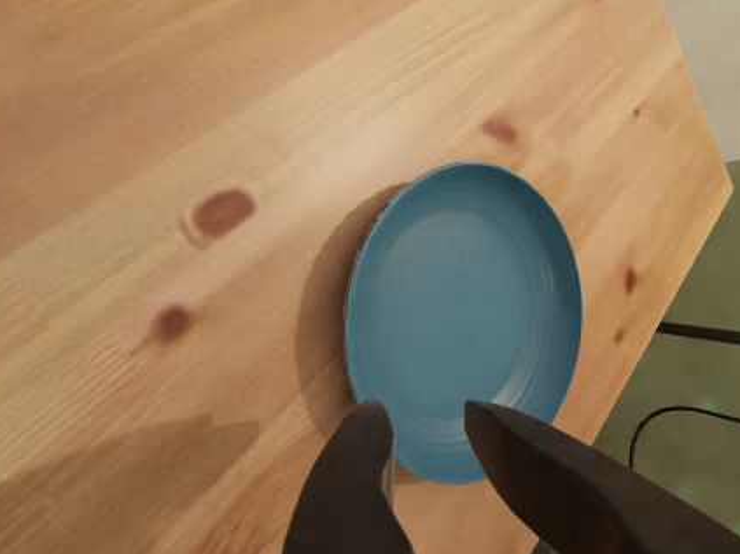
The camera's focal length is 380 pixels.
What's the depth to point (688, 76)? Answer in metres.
0.425 metres.
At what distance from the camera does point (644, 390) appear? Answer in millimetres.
927 millimetres.
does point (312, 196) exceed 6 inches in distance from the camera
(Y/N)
Y.
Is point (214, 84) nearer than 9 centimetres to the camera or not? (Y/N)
N.
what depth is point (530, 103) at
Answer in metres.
0.299 metres.
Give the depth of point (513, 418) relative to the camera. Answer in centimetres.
12.0 centimetres.
